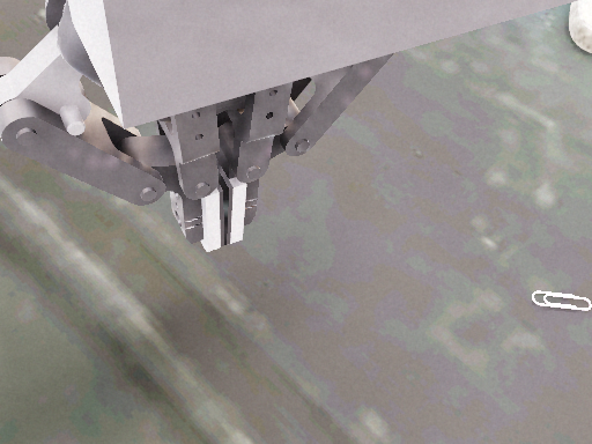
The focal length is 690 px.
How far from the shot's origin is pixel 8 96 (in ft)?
0.57

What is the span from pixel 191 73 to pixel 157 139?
134 mm

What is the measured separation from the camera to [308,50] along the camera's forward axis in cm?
10.2

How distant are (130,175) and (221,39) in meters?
0.12

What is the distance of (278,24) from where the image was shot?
95 mm

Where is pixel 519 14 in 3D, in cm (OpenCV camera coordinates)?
(3.9, -3.6, 11.9)

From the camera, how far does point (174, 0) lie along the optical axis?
0.275 ft

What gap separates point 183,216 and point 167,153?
30 mm

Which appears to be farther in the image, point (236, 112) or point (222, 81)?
point (236, 112)

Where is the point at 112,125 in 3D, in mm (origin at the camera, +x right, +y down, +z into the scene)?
(-57, -30, 213)

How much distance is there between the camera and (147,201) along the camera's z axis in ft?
0.72

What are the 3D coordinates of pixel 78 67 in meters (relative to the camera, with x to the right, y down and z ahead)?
(-0.054, -0.038, 0.170)

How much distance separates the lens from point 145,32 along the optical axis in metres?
0.09

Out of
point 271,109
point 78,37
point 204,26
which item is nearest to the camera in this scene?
point 204,26

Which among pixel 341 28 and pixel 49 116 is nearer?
pixel 341 28

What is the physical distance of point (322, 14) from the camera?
0.10 meters

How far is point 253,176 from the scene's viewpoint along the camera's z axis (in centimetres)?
23.2

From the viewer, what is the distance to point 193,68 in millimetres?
94

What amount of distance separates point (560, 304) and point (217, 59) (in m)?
0.27

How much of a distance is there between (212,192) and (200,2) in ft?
0.48

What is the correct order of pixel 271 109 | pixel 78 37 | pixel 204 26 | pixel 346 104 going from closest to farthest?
pixel 204 26
pixel 78 37
pixel 271 109
pixel 346 104

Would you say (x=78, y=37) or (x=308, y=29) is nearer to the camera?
(x=308, y=29)
